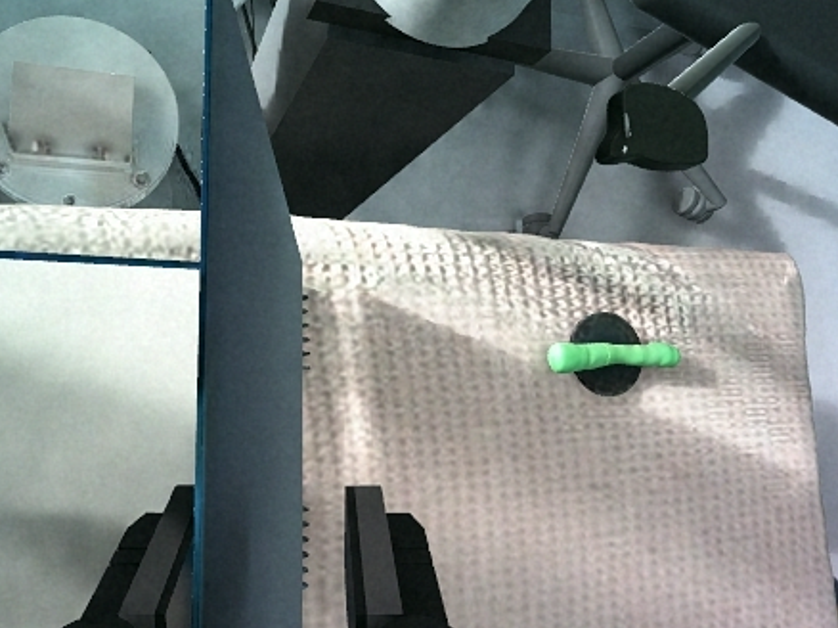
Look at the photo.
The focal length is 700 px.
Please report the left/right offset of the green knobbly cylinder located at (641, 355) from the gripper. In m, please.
Maybe 0.221 m to the right.
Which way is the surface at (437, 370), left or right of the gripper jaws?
Should be right.
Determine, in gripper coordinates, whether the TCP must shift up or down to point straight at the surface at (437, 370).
It's down.
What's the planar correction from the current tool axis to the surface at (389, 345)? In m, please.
The gripper should go 0.046 m to the right and 0.069 m down.
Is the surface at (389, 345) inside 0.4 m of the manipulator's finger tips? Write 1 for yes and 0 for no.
1
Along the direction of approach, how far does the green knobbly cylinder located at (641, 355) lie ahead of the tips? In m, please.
0.337 m ahead.
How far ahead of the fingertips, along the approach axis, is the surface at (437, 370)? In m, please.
0.307 m or so.
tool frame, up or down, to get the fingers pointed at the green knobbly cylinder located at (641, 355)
The gripper should go down.
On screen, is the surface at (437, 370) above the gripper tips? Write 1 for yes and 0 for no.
1.
